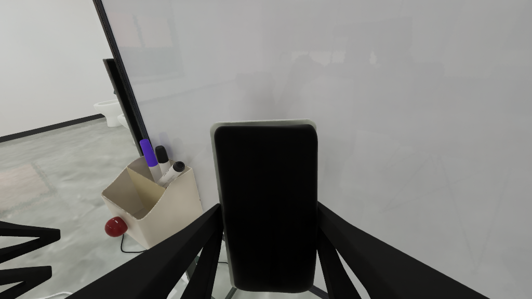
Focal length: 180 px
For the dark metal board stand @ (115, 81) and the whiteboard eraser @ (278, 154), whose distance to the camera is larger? dark metal board stand
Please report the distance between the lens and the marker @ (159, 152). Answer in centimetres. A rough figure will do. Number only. 31
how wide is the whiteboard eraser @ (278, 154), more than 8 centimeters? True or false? False
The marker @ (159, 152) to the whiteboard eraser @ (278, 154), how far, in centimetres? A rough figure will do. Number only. 29
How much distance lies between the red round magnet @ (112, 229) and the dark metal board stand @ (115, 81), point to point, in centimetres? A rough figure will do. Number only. 23
